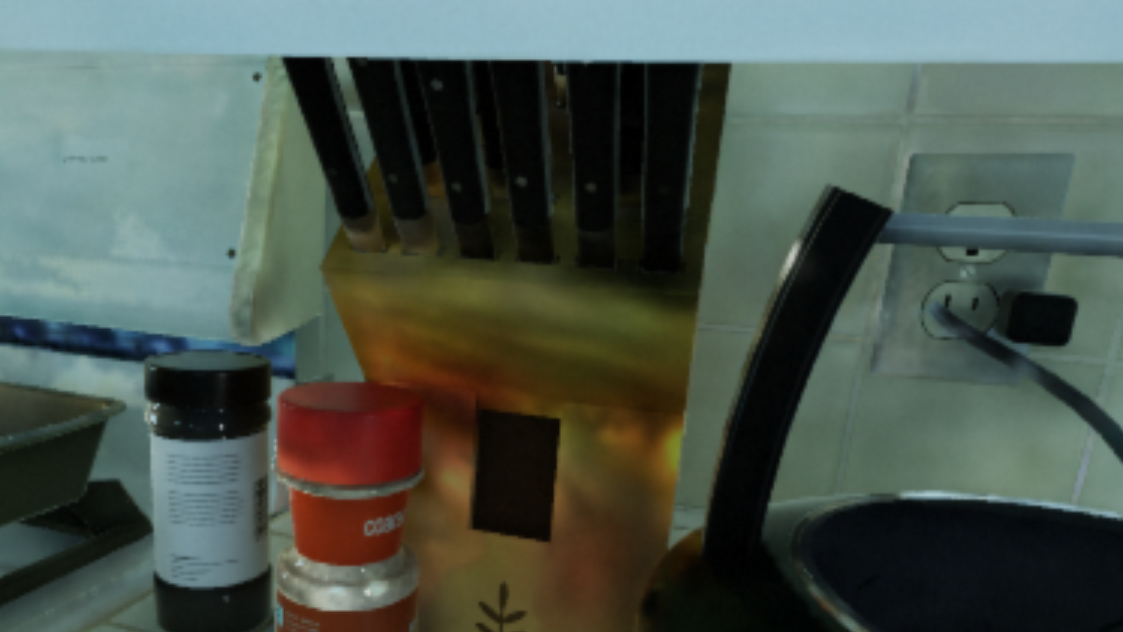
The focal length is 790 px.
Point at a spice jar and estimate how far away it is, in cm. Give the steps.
Location: (341, 588)
Edge pixels: (273, 612), (417, 612)
Size in the image = 417 - 273 = 144 px
True size ~ 4.3 cm
Distance from the camera = focal length * true size / size in the image = 790 * 4.3 / 144 = 23.6 cm
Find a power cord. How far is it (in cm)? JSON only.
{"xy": [1067, 395], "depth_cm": 35.5}
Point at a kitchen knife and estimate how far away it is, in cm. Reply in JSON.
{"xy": [362, 209], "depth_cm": 20.5}
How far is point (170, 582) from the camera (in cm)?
29.8
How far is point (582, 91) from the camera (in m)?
0.159
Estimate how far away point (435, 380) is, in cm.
25.1
